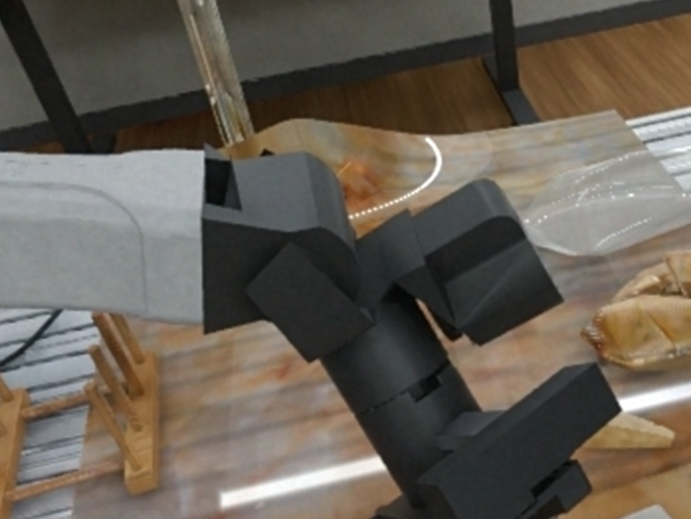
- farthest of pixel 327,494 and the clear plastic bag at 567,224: The clear plastic bag at 567,224.
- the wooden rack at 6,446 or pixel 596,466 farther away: The wooden rack at 6,446.
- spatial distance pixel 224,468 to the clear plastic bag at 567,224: 0.382m.
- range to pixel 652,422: 0.580m.
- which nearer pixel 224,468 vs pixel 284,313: Pixel 284,313.
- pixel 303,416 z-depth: 0.691m.
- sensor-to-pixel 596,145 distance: 0.947m.
